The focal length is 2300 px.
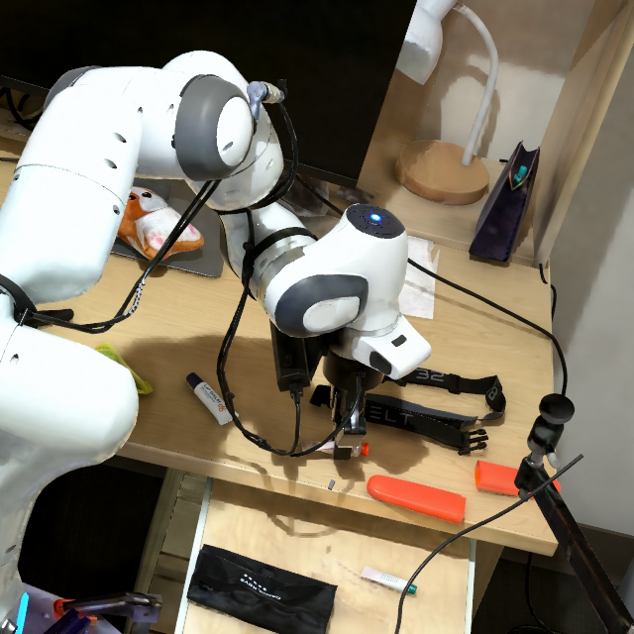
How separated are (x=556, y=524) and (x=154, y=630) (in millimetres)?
892

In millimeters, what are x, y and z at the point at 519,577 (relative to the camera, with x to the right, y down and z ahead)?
(343, 440, 3898)

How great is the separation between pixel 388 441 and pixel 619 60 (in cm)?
60.9

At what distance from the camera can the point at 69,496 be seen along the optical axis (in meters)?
3.771

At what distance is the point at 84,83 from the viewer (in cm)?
226.8

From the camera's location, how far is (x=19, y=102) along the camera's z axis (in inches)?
125.26

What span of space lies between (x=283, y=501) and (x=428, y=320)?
380 millimetres

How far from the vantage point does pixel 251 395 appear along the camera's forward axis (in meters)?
2.884

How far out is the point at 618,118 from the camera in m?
3.390

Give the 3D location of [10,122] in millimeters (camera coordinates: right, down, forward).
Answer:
(-423, -269, 3181)

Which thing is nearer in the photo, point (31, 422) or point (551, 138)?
point (31, 422)

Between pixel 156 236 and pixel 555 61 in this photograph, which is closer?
pixel 156 236

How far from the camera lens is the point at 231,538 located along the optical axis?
2783 millimetres

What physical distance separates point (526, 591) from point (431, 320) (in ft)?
1.707

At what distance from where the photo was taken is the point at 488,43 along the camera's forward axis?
320.6 cm

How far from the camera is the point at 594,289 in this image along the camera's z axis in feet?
11.751

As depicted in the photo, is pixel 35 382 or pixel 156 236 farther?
pixel 156 236
